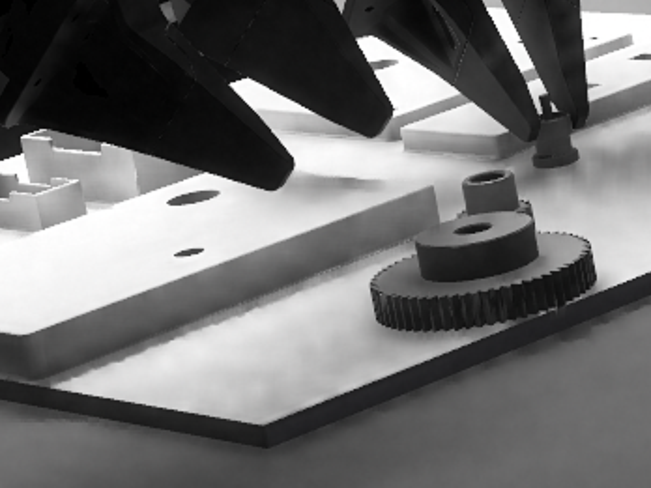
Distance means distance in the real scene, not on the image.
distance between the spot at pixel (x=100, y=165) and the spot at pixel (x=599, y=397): 0.3 m
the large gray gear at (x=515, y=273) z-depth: 1.2 m
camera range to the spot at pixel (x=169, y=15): 1.8 m
